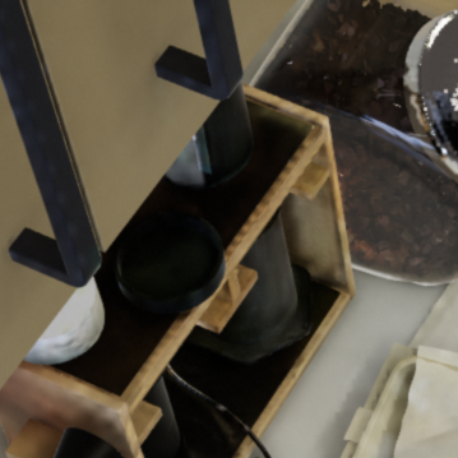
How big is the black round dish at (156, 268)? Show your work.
Physical span ≈ 6.8 cm
Opposite edges: (117, 279), (221, 245)
Span in pixels = sqrt((221 - 117)^2 + (279 - 245)^2) = 109 px
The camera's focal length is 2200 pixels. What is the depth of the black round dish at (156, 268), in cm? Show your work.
Distance from the camera = focal length * physical span / span in pixels = 2200 * 6.8 / 109 = 137.2 cm
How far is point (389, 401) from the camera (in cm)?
151.8
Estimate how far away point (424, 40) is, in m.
1.477
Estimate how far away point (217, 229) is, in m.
1.397
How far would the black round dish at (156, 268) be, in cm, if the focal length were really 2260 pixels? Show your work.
Distance from the camera = focal length * physical span / span in pixels = 2260 * 6.8 / 109 = 141.0 cm
